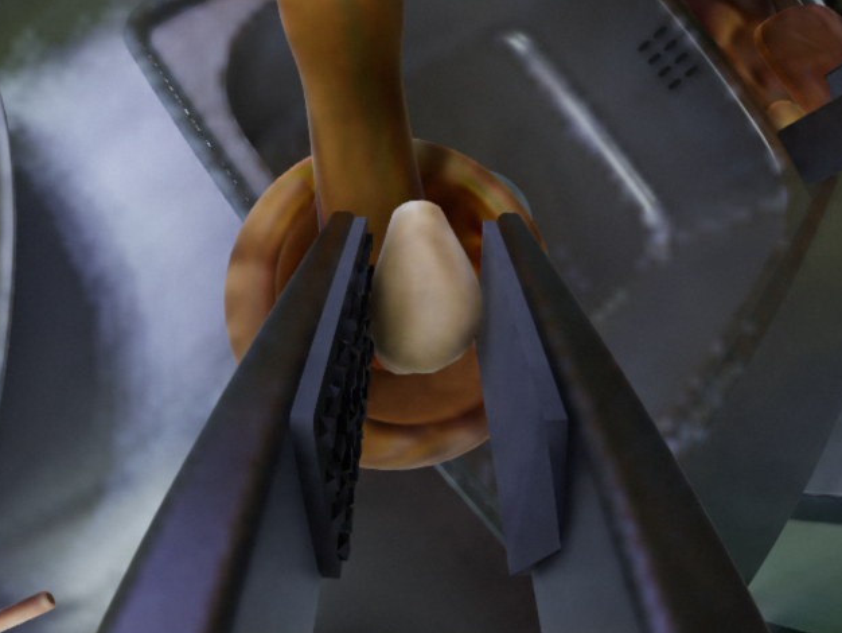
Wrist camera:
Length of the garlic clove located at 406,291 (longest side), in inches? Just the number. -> 1.1
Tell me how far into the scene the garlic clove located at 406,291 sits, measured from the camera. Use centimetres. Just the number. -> 7.7
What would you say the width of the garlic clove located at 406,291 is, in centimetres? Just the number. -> 1.7
